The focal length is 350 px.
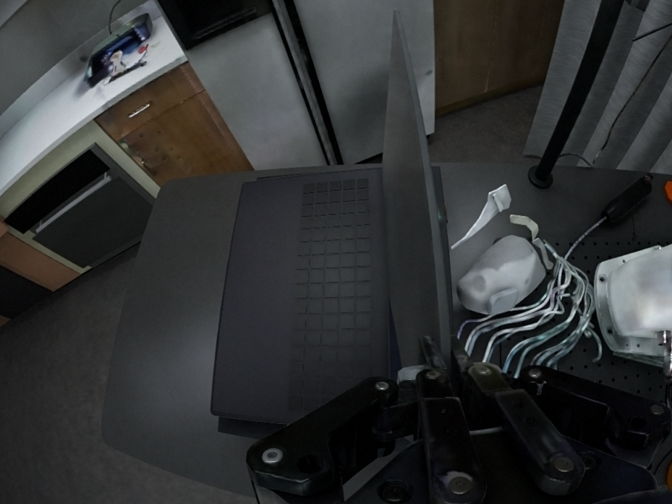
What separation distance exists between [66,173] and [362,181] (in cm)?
136.9

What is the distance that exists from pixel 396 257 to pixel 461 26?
1425 mm

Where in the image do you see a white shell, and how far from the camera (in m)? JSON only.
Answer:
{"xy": [498, 271], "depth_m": 0.415}

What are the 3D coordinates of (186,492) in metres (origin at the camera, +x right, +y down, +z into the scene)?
(-0.673, 1.085, 1.219)

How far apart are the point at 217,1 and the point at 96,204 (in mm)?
1089

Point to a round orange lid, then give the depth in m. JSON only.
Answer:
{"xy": [670, 467], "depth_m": 0.298}

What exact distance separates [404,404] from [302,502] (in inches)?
2.04

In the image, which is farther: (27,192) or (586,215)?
(27,192)

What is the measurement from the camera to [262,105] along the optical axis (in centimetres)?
116.4

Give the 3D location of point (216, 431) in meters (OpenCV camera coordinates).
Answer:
(-0.193, 0.289, 0.492)

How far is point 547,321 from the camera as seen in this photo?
446mm

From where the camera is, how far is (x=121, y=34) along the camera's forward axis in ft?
3.59

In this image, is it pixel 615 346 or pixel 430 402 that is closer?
pixel 430 402

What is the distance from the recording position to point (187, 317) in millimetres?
588

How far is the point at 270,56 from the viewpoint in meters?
1.00

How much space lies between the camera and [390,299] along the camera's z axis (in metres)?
0.36

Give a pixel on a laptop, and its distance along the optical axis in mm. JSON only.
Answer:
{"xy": [346, 303], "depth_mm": 403}

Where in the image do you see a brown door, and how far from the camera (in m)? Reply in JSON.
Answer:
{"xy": [521, 14], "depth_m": 1.217}

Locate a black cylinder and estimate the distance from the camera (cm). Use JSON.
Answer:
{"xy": [629, 199], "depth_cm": 47.2}

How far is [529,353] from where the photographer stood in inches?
17.46

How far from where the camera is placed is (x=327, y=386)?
366 millimetres

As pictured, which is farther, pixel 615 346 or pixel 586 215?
pixel 586 215
